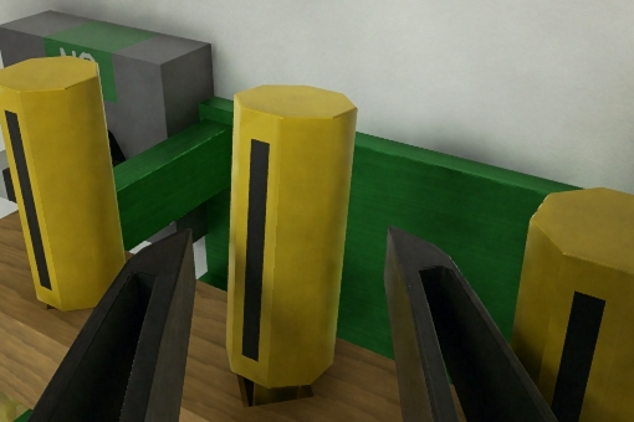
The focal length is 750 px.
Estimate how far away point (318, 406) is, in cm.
11.2
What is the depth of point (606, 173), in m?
0.164
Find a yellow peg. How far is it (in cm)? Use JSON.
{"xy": [306, 219], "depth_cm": 10.1}
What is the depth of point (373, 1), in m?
0.179
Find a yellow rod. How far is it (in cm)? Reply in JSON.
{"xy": [73, 276], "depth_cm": 13.0}
